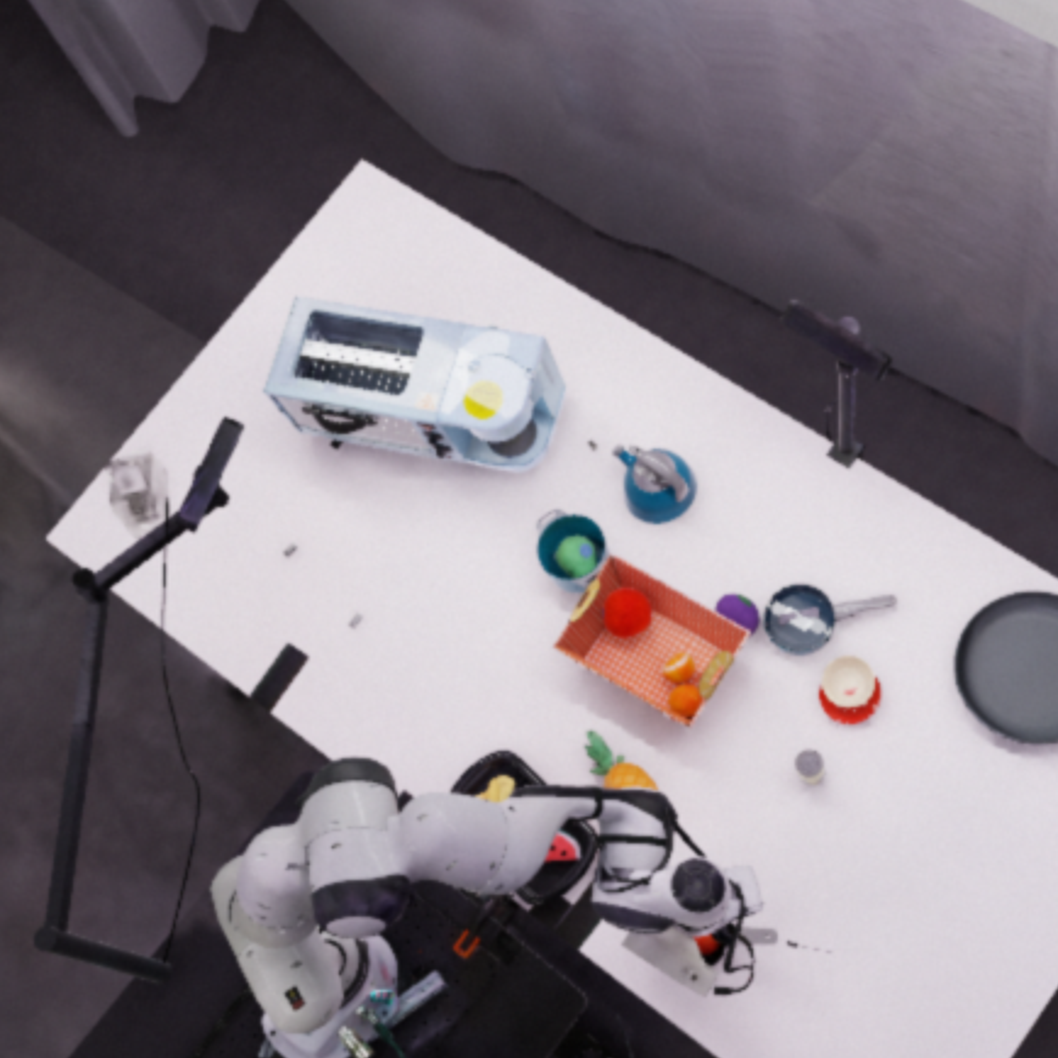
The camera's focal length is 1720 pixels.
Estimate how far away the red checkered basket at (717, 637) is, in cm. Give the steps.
Real span ≈ 26.5 cm
Edge pixels: (580, 598), (721, 681)
Apparent span = √((721 - 580)² + (681 - 598)²) = 164 px
Depth = focal length · real span / apparent span = 1720 · 26.5 / 164 = 277.9 cm
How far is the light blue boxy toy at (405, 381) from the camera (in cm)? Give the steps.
Real span ≈ 49.0 cm
Edge pixels: (273, 358), (562, 409)
Apparent span = √((562 - 273)² + (409 - 358)²) = 293 px
Depth = focal length · real span / apparent span = 1720 · 49.0 / 293 = 287.6 cm
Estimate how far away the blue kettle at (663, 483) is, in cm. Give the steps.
Real span ≈ 12.0 cm
Edge pixels: (624, 483), (696, 483)
Apparent span = 696 - 624 = 72 px
Depth = focal length · real span / apparent span = 1720 · 12.0 / 72 = 286.7 cm
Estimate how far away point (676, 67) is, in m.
3.086
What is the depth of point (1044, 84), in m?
2.472
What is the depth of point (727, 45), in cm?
290.8
